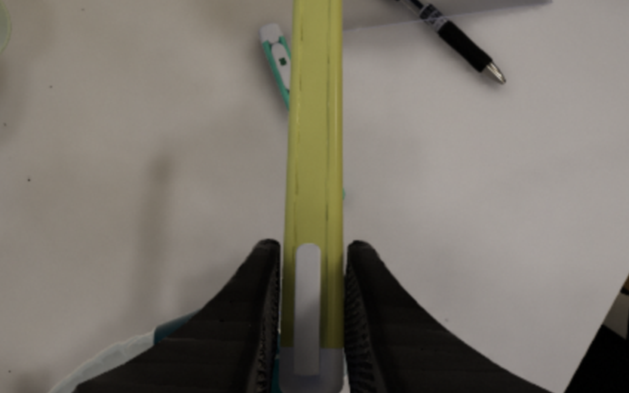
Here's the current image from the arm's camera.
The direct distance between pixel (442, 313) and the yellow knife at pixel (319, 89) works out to 7.4 in.
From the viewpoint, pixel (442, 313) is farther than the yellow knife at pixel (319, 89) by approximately 5.7 in.
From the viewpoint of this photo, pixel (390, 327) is 3.0 in away.
